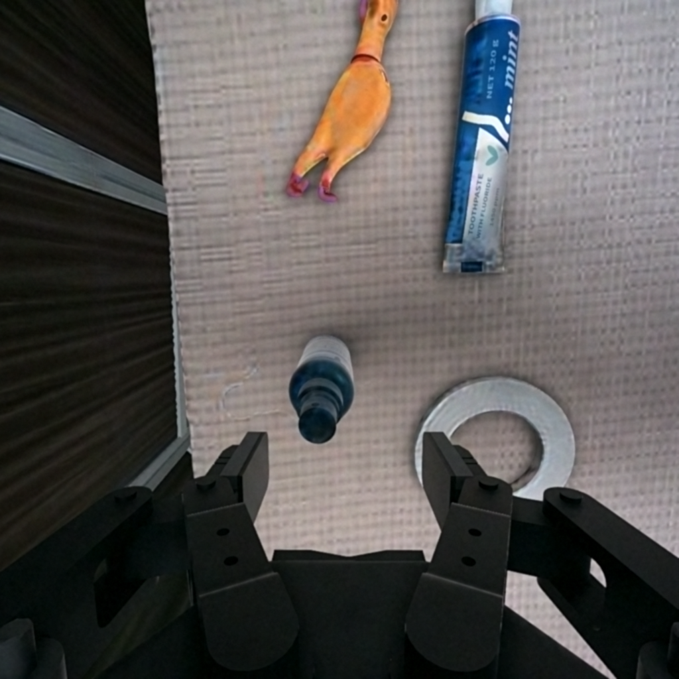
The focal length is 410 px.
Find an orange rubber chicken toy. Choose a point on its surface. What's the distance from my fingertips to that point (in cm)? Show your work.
Where the fingertips would meet: pixel (345, 458), depth: about 15.0 cm
Orange rubber chicken toy: pixel (356, 87), depth: about 27.4 cm
Ahead = object depth - fingertip depth = 27.4 - 15.0 = 12.4 cm
Right of the fingertips: about 0.9 cm
Down from the fingertips: about -21.4 cm
Total distance = sqrt(ahead^2 + right^2 + down^2) = sqrt(12.4^2 + 0.9^2 + (-21.4)^2) = 24.7 cm
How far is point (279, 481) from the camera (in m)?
0.36
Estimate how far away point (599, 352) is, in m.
0.34
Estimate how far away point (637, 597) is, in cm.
7.5
